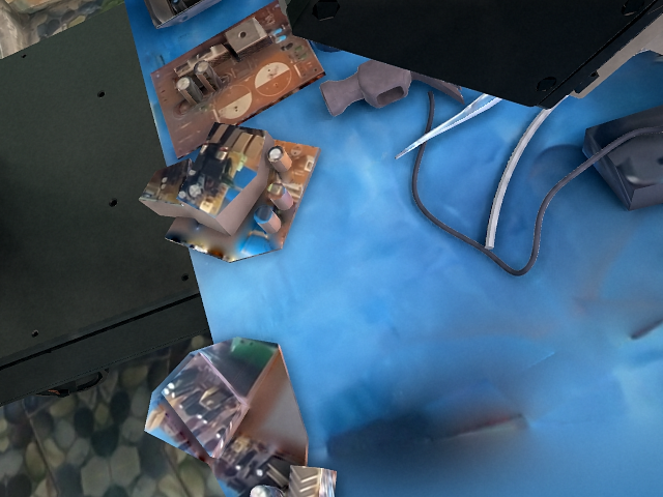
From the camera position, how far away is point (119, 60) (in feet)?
3.15

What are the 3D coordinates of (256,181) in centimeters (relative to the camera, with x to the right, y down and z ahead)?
(-5.6, -5.0, 49.0)

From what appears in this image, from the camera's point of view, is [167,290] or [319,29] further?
[167,290]

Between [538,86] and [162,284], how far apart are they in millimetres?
674

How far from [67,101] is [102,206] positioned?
202mm

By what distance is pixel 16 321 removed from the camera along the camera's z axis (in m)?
0.83

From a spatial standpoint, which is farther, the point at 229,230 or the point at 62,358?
the point at 62,358

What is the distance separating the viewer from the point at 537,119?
457 mm

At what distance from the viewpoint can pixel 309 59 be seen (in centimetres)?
54.1

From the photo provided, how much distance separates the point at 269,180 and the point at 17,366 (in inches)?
20.79

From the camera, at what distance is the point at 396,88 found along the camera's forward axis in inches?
19.70

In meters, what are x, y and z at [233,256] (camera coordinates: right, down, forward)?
(-0.073, 0.006, 0.491)

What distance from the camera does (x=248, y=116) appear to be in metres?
0.54

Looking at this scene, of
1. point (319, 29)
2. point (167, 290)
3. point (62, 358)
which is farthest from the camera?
point (62, 358)

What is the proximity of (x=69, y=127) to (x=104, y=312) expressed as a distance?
11.82 inches

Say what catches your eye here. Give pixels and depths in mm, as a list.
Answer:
- light grey cord [490, 244]: 431 mm
- large brown circuit board [210, 86]: 552 mm
- dark grey cord [413, 182]: 469 mm

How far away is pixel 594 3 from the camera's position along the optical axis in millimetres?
147

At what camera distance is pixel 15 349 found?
2.676 ft
